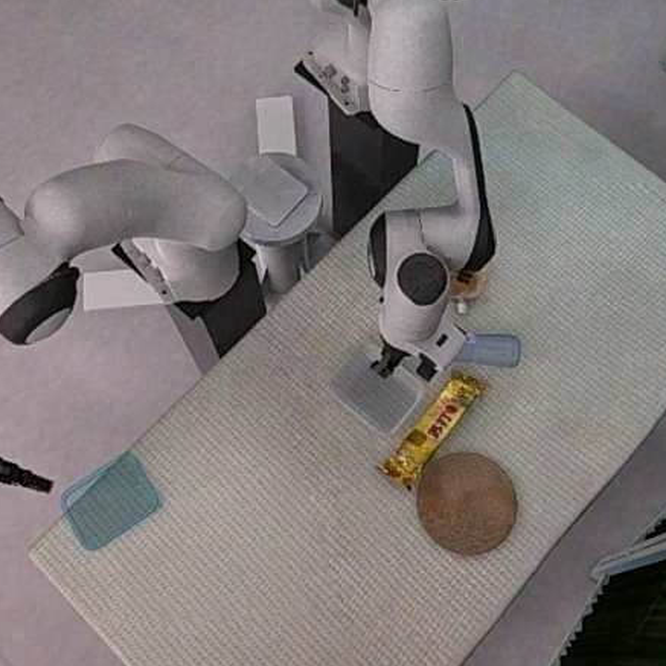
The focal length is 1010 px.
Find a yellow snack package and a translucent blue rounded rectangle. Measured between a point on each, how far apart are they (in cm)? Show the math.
Yellow snack package: at (436, 416), depth ≈ 166.2 cm
Translucent blue rounded rectangle: at (131, 502), depth ≈ 166.4 cm
Offset in the image plane ≈ 52.2 cm
Depth offset = 166.4 − 166.2 = 0.2 cm
Distance = √(offset in the image plane² + depth offset²) = √(52.2² + 0.2²) = 52.2 cm
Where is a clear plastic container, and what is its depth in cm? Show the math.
Location: (387, 412)
Opposite edges: (343, 362), (411, 417)
Size in pixels = √((411 − 343)² + (417 − 362)²) = 87 px
Actual size ≈ 14.5 cm
Depth = focal length × actual size ÷ size in pixels = 1010 × 14.5 ÷ 87 = 168.3 cm
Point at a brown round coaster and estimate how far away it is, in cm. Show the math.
Location: (485, 496)
Opposite edges: (467, 453), (467, 556)
Size in pixels = 556 − 453 = 103 px
Actual size ≈ 16.3 cm
Depth = focal length × actual size ÷ size in pixels = 1010 × 16.3 ÷ 103 = 159.8 cm
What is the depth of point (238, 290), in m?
1.847
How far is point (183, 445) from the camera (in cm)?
170.0
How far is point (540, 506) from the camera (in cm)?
164.4
